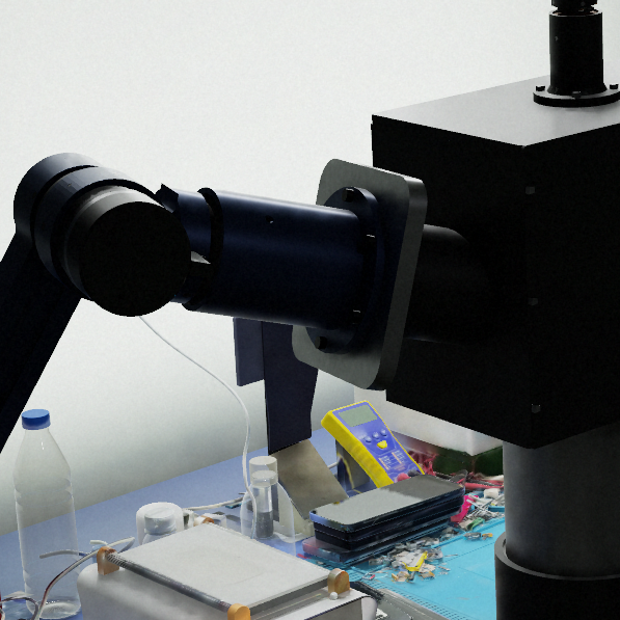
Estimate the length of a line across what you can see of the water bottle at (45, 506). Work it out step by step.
True size ≈ 5.9 cm
Endpoints: (16, 510), (73, 504)
Size in pixels = √((73 − 16)² + (510 − 504)²) = 57 px
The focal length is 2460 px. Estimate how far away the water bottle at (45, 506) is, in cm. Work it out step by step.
Depth = focal length × true size ÷ size in pixels = 2460 × 5.9 ÷ 57 = 254.6 cm
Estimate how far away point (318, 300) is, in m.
1.856
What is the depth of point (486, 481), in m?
2.886
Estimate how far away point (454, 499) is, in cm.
277.2
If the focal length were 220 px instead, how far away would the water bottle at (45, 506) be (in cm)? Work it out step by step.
Depth = focal length × true size ÷ size in pixels = 220 × 5.9 ÷ 57 = 22.8 cm
